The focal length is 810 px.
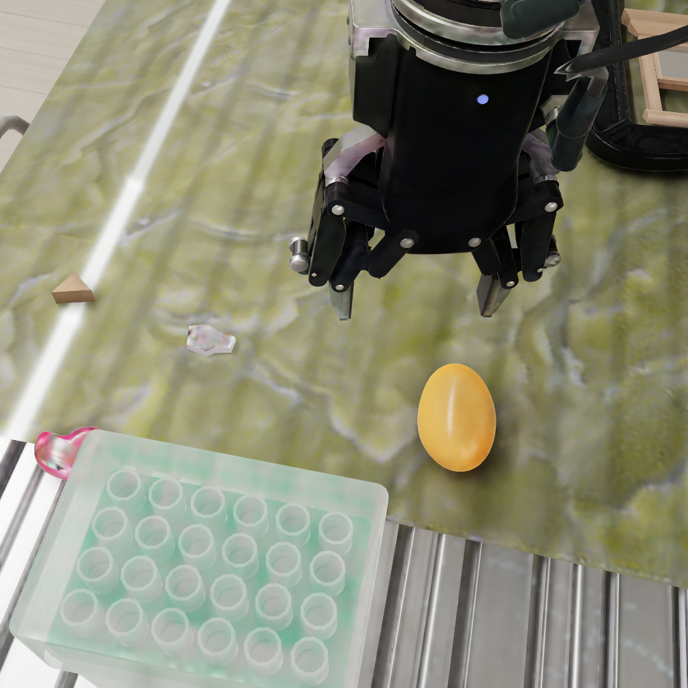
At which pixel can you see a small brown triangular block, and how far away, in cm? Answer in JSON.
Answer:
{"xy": [72, 284], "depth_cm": 54.4}

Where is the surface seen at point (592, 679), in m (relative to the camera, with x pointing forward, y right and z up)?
(0.437, 0.135, -0.182)

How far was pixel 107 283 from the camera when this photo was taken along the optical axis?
0.564 m

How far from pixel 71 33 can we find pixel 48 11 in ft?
0.331

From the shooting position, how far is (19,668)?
1.398ft

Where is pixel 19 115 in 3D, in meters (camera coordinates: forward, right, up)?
(1.709, -0.686, 0.483)

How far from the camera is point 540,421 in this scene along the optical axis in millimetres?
521

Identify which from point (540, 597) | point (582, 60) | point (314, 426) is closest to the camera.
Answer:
point (582, 60)

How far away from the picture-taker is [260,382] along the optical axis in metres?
0.527

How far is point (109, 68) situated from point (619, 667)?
1.940 ft

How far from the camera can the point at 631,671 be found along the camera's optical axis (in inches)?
17.34

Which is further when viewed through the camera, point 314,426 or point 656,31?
point 656,31

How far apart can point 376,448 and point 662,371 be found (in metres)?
0.205

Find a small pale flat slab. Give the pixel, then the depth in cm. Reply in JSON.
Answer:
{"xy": [203, 336], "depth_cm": 53.4}

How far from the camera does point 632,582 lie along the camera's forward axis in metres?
0.467

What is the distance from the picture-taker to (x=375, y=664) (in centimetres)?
44.7

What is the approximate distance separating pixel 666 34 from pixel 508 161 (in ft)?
0.425

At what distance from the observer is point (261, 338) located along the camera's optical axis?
545mm

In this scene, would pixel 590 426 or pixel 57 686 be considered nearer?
pixel 57 686
